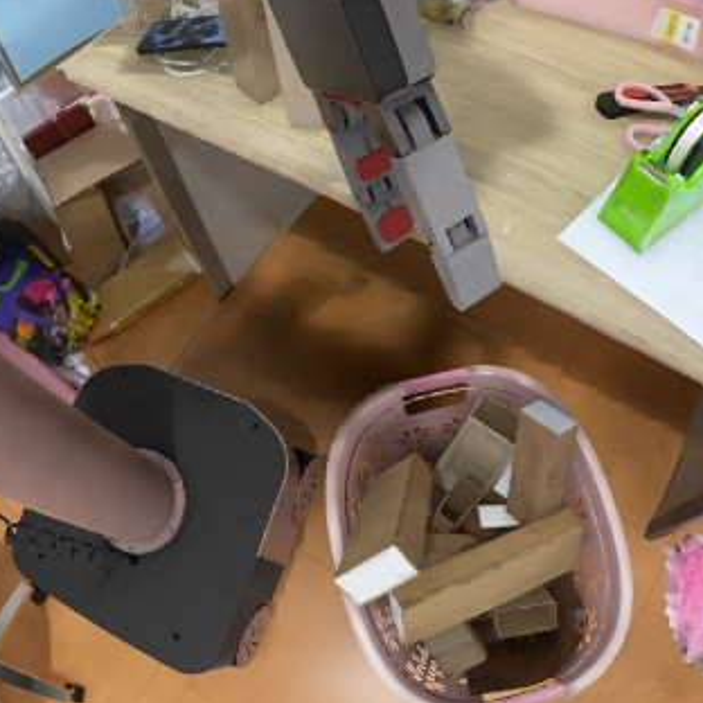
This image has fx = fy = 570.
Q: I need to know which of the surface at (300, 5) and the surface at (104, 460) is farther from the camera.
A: the surface at (104, 460)
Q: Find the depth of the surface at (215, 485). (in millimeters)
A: 974 mm
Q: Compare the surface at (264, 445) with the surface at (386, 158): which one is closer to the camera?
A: the surface at (386, 158)
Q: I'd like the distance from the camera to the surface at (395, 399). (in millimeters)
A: 821 mm
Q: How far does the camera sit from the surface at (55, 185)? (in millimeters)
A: 1268 mm
